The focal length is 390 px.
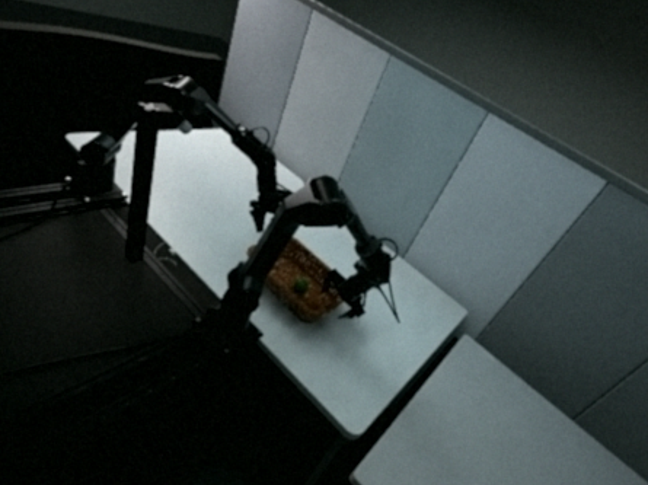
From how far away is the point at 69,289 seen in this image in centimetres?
93.8

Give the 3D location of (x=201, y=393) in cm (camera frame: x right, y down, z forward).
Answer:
(-48.2, 61.2, 164.9)

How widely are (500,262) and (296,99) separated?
105.9 cm

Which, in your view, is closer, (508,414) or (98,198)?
(508,414)

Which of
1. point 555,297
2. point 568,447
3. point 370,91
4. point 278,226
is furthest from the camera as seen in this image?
point 370,91

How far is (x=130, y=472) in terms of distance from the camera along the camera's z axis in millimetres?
1149

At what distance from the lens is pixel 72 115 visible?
171.5 centimetres

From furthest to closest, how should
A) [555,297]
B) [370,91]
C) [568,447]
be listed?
[370,91], [555,297], [568,447]

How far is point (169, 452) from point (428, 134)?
1322 mm

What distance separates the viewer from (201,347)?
71.53 inches

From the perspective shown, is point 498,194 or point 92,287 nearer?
point 92,287

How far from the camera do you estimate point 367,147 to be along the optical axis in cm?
150.3

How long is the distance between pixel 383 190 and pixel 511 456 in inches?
38.14

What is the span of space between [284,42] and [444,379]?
1.42 meters

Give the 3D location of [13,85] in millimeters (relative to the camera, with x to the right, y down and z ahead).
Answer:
(-1052, -542, 1484)

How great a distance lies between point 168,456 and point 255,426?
41.3 cm

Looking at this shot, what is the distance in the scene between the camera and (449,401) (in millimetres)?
1032

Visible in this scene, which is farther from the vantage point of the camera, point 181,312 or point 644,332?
point 644,332

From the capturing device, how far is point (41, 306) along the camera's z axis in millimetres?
886

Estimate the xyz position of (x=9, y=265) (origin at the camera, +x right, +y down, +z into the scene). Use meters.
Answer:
(-0.676, 0.050, 0.940)

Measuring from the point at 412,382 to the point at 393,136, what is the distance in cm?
103.7

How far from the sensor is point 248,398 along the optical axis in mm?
1691

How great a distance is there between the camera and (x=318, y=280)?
1218 millimetres
